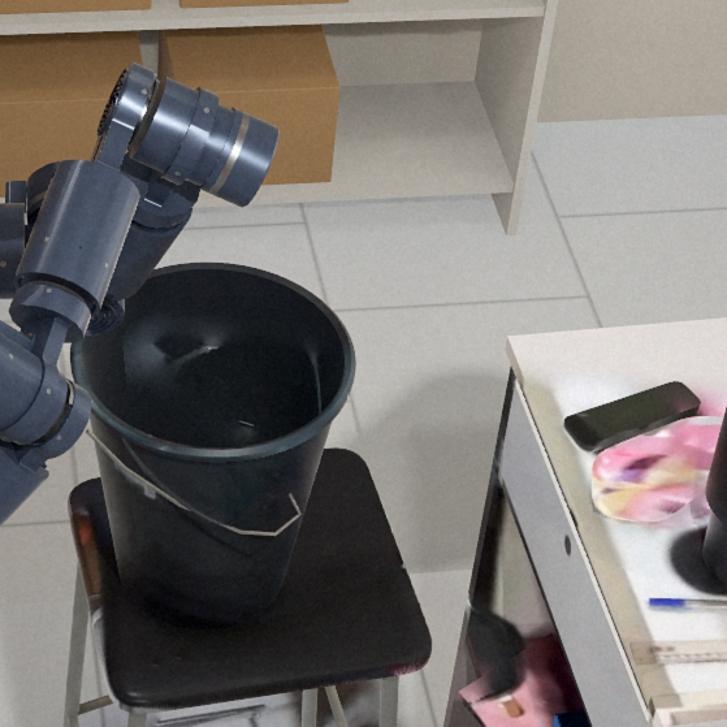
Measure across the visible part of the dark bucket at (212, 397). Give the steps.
Physical size ≈ 39.7 cm
Edges: (129, 596), (246, 266)
Apparent size = sqrt((246 - 129)^2 + (596 - 266)^2) = 350 px
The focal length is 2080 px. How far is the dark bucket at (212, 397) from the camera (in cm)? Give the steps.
Depth = focal length * physical size / apparent size = 2080 * 39.7 / 350 = 235.9 cm
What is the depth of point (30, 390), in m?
1.58
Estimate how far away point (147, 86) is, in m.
1.69
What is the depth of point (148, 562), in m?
2.27
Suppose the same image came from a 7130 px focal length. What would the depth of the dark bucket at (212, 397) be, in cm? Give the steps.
Depth = focal length * physical size / apparent size = 7130 * 39.7 / 350 = 808.7 cm
